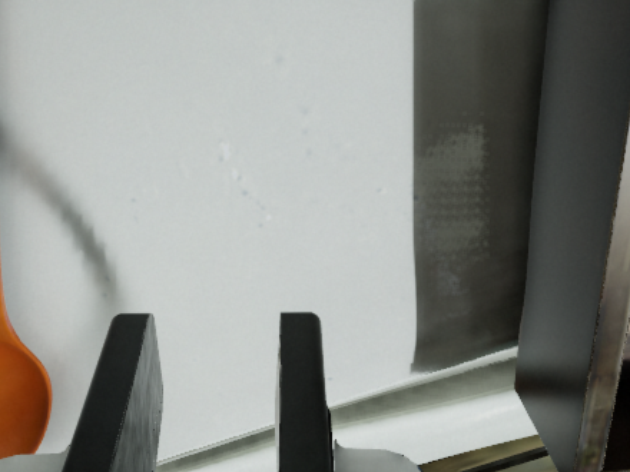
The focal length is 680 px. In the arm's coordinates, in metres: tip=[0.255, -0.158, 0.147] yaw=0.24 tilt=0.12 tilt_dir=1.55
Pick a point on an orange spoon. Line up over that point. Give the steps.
Orange spoon: at (9, 421)
Going straight down, the gripper lands at: (236, 164)
Error right in the picture ≈ -0.084 m
Error up in the picture ≈ -0.091 m
Picture right, in the arm's axes = (cos(yaw), sin(yaw)) = (cos(0.24), sin(0.24)) = (0.971, 0.238)
Picture up, in the arm's axes = (-sin(yaw), cos(yaw)) = (-0.238, 0.971)
Move = error right × picture right + error up × picture up = -0.084 × (0.971, 0.238) + (-0.091) × (-0.238, 0.971) = (-0.060, -0.108) m
Target = tip + move = (0.255, -0.158) + (-0.060, -0.108) = (0.195, -0.266) m
Length of the move = √((-0.060)² + (-0.108)²) = 0.124 m
Lined up before the move (within 0.02 m)? 0.124 ≥ 0.02, so no
